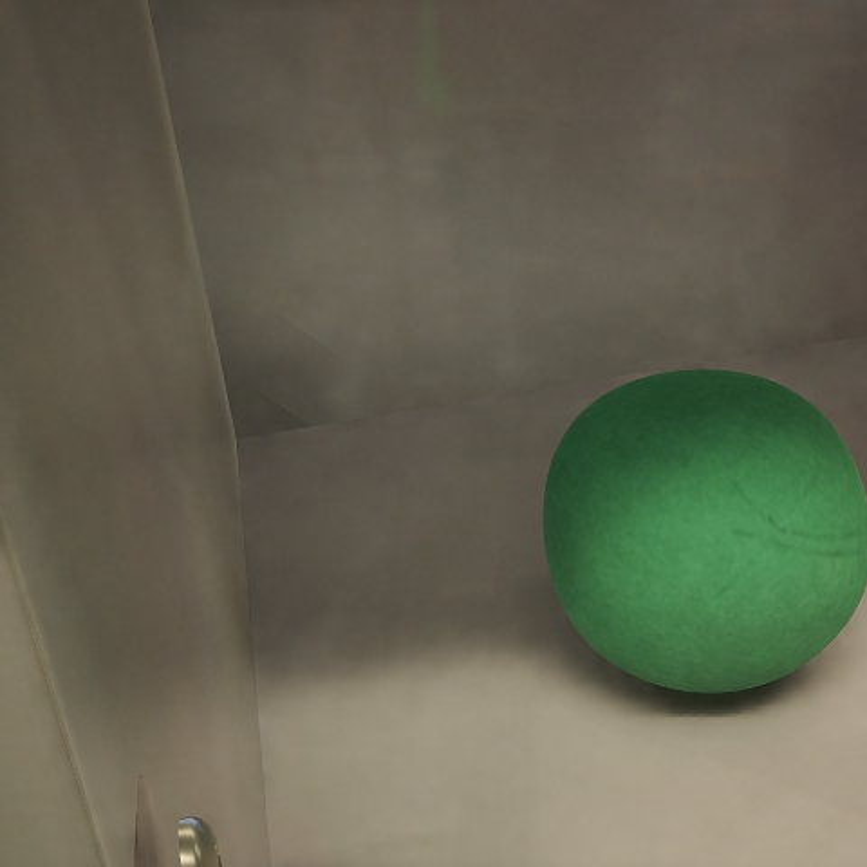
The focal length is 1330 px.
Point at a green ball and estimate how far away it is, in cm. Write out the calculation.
Location: (649, 515)
Edges: (708, 368), (708, 693)
Size in the image = 693 - 368 = 325 px
True size: about 6.0 cm
Distance = focal length * true size / size in the image = 1330 * 6.0 / 325 = 24.6 cm
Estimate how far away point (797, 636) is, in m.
0.236
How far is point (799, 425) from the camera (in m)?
0.238
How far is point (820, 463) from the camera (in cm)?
23.6
